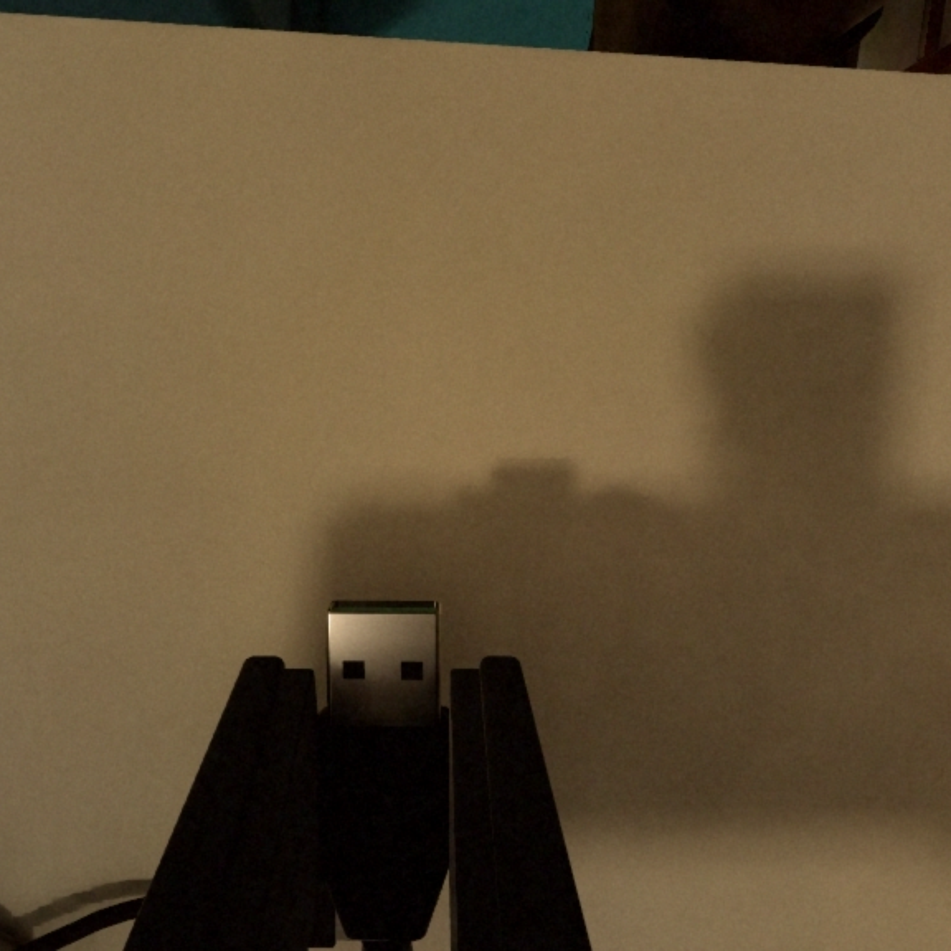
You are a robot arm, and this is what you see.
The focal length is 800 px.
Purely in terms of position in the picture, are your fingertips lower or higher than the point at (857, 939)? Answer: higher
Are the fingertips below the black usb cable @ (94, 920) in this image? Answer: no
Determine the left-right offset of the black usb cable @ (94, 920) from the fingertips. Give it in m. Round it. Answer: left by 0.05 m
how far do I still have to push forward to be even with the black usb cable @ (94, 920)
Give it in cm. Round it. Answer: approx. 2 cm
